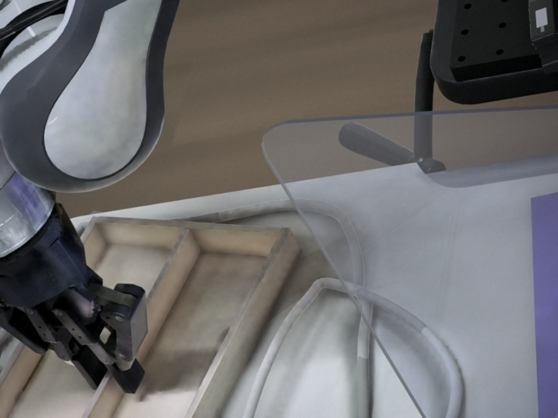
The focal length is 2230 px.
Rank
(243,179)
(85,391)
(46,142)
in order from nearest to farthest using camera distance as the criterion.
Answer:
(46,142) < (85,391) < (243,179)

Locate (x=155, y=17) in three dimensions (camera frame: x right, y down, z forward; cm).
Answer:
(-7.3, -11.4, 132.4)

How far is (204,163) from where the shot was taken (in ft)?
9.607

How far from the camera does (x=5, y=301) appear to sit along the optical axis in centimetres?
150.7

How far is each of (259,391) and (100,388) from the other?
0.434 ft

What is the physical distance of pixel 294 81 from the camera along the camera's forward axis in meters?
2.977

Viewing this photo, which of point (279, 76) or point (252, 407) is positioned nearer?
point (252, 407)

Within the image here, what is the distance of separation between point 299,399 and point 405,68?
4.608 ft

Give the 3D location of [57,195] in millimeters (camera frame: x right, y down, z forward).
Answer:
(-298, -19, 2995)

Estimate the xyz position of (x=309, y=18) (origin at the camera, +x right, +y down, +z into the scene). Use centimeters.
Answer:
(4.2, -26.2, 306.1)

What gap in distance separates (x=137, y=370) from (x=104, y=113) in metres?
0.318

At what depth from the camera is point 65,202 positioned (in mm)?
2977

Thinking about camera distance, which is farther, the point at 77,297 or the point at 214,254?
the point at 214,254

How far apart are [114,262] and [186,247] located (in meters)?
0.075

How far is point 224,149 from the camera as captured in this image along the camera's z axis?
293.2cm

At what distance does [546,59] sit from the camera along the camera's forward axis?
5.358ft

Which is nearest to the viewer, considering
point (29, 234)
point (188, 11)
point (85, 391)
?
point (29, 234)

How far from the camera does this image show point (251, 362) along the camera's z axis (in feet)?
5.229

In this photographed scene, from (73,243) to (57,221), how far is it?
25 mm

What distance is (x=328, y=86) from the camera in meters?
2.944

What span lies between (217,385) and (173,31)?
1.639m

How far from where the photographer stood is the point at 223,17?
3137mm
